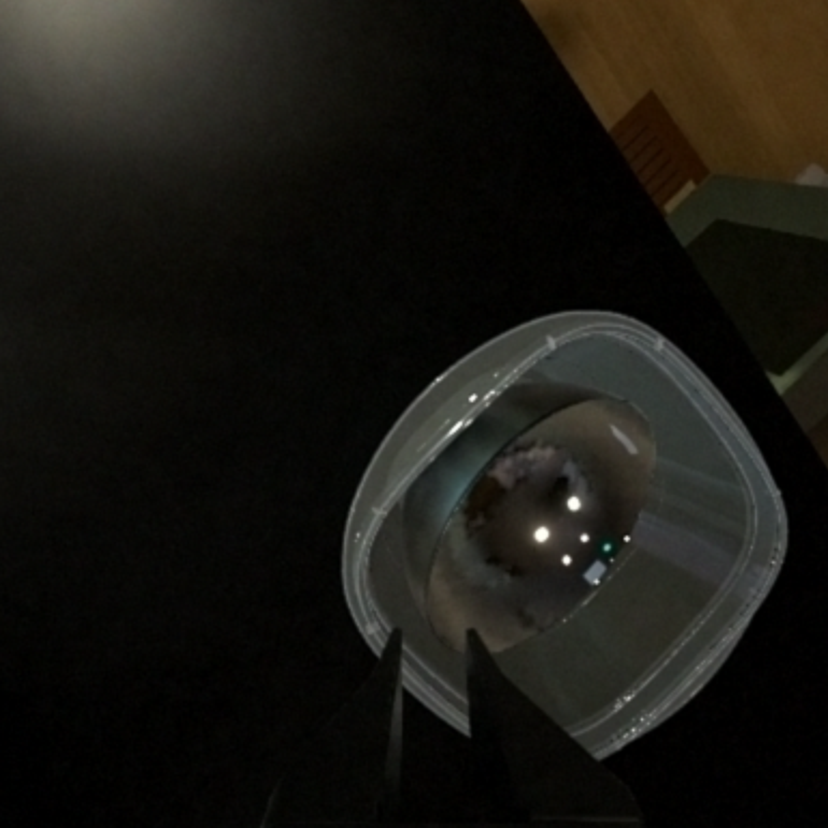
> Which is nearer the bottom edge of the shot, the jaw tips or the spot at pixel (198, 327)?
The jaw tips
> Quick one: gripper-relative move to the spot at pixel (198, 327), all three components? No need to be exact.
Left 10 centimetres, up 9 centimetres, forward 9 centimetres
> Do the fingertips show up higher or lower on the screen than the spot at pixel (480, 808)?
Higher
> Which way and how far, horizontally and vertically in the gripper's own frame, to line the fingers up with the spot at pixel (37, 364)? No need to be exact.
Left 16 centimetres, up 8 centimetres
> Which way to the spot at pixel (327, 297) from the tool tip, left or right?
Left
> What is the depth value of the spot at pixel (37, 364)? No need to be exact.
28 centimetres
